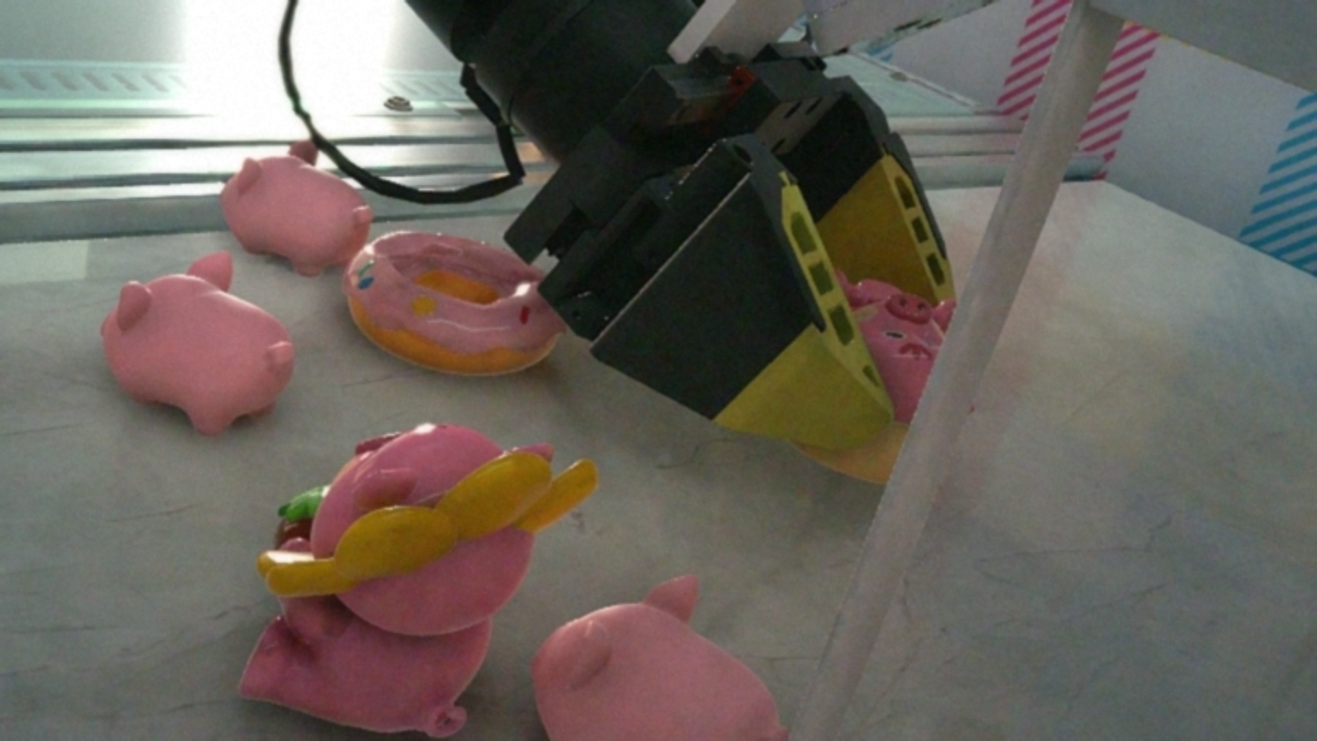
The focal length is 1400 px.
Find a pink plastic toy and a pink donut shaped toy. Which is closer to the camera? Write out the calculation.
Pink plastic toy: pixel (232, 345), depth ≈ 30.7 cm
Pink donut shaped toy: pixel (427, 325), depth ≈ 36.0 cm
Compare the depths: 30.7 < 36.0
Closer to the camera: pink plastic toy
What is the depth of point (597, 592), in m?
0.30
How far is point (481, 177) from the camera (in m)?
0.52
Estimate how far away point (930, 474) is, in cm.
19.8
